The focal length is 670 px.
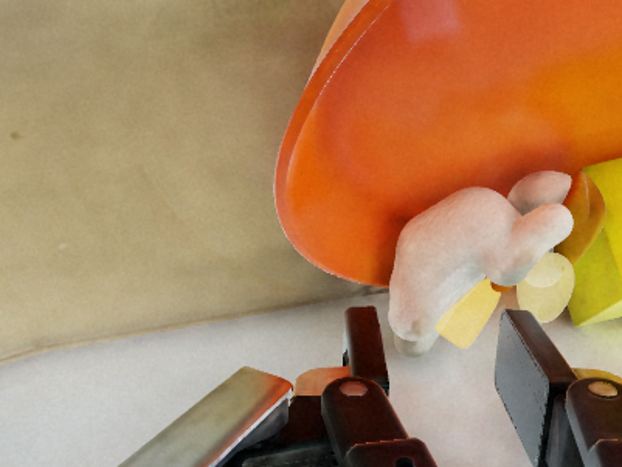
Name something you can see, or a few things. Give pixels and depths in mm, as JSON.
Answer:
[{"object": "pale pink toy", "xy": [501, 249], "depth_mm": 173}]

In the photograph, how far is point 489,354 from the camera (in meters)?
0.200

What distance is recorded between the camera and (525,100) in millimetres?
156

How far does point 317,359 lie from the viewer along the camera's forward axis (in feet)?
0.696

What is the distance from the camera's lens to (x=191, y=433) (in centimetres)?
10.1

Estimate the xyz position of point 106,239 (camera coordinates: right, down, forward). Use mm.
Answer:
(-64, 2, 216)

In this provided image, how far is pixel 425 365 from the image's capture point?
0.201 metres

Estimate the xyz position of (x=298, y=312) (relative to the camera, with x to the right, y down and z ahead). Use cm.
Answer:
(-0.4, 2.8, 23.5)

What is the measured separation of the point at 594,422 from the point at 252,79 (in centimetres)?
12.4

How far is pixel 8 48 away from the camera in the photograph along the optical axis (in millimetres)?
182

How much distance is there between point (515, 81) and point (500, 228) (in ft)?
0.136

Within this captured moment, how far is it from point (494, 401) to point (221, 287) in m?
0.098

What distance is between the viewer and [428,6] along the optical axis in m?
0.122

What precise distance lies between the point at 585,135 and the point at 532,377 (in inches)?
2.92

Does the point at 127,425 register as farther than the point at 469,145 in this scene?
Yes

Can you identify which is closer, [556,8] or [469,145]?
[556,8]

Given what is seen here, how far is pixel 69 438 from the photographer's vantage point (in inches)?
7.92

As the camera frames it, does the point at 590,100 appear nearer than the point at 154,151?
Yes
